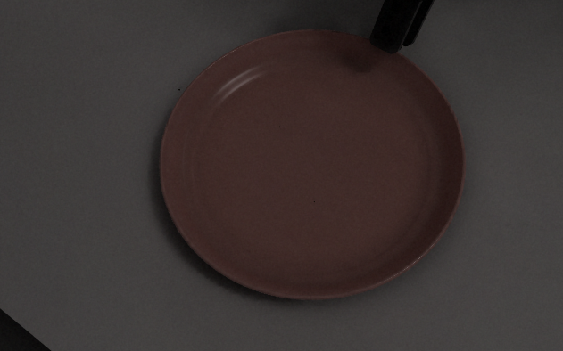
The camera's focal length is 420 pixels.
What is the depth value of the pink plate at (368,183)?

It's 28.6cm away.

How much distance separates the camera from pixel (334,271)?

I'd estimate 26.0cm.

Where along the depth axis is pixel (284,17), counting from the camera?

36.2cm, roughly.

How far is it from the pink plate at (368,183) over to pixel (459,194)?

About 5.8cm.

Along the viewing direction, how far away is pixel (4,20)?

The camera is 38.2cm from pixel (4,20).

Depth to pixel (252,263), please.

26.4cm from the camera.

